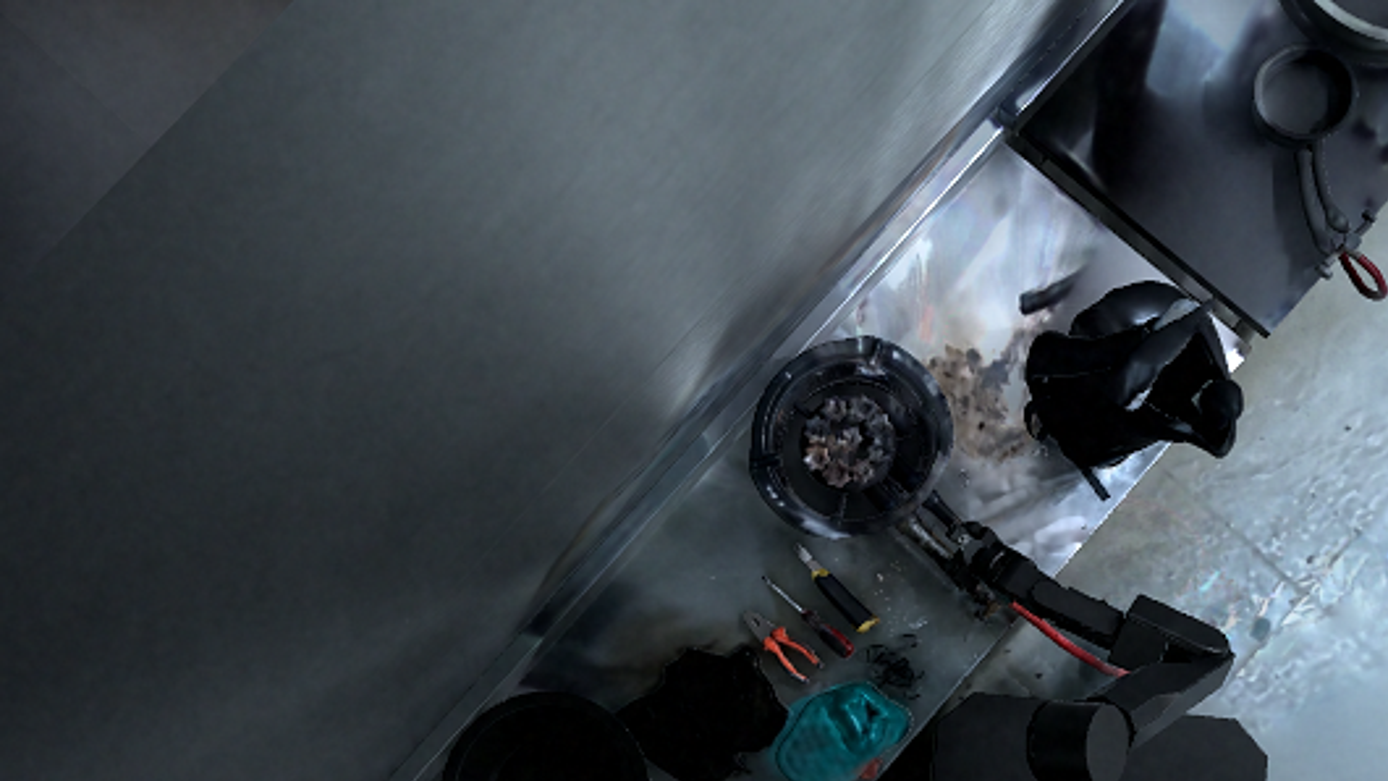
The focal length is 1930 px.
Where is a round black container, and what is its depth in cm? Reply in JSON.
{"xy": [538, 777], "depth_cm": 333.6}
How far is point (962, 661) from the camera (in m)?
3.356
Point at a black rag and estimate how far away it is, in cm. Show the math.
Position in the image: (734, 703)
Opposite edges: (656, 764), (762, 669)
Size in pixels = √((762 - 656)² + (764 - 669)²) = 142 px
True size ≈ 24.4 cm
Depth = focal length · true size / size in pixels = 1930 · 24.4 / 142 = 331.6 cm
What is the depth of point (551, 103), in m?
1.778
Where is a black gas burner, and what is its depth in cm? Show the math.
Position in the image: (836, 457)
Opposite edges: (751, 422), (950, 454)
Size in pixels = √((950 - 751)² + (454 - 422)²) = 202 px
True size ≈ 34.0 cm
Depth = focal length · true size / size in pixels = 1930 · 34.0 / 202 = 324.9 cm
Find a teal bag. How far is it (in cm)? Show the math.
Position in the image: (821, 761)
Opposite edges: (787, 778), (884, 696)
Size in pixels = √((884 - 787)² + (778 - 696)²) = 127 px
True size ≈ 21.9 cm
Depth = focal length · true size / size in pixels = 1930 · 21.9 / 127 = 332.8 cm
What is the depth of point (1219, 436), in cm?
321.0
